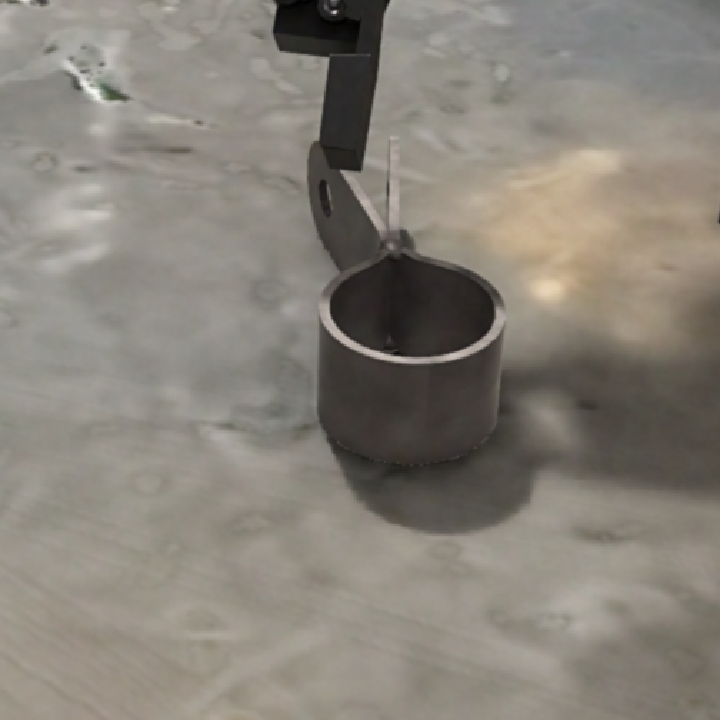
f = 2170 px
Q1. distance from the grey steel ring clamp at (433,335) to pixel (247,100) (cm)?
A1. ~11.8 cm

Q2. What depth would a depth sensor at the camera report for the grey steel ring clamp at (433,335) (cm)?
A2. ~44.9 cm

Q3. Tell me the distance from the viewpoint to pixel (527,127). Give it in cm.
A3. ~53.6 cm

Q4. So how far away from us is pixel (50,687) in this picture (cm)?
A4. ~37.5 cm

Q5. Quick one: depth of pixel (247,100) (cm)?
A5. ~54.2 cm

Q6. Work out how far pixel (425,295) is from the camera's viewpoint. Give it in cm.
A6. ~44.5 cm

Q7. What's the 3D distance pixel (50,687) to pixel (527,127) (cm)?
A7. ~21.9 cm

